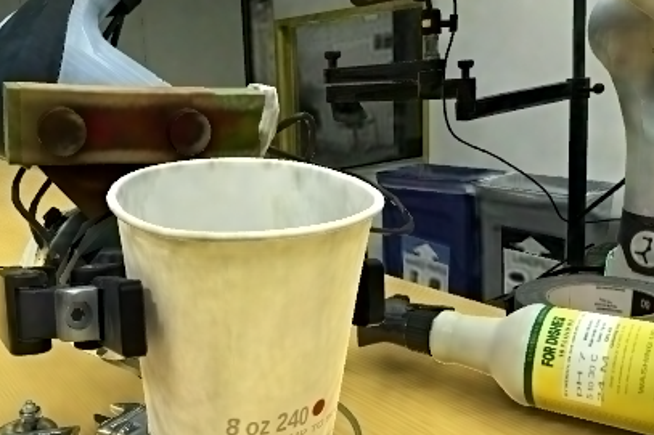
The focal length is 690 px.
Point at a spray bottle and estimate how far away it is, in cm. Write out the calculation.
Location: (550, 349)
Opposite edges: (580, 418), (598, 313)
Span in pixels = √((598 - 580)² + (418 - 313)²) = 107 px
Physical span ≈ 6.7 cm
Distance = focal length · physical span / span in pixels = 690 · 6.7 / 107 = 43.2 cm
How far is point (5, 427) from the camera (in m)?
0.46
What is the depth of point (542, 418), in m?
0.46
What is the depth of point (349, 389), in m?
0.52
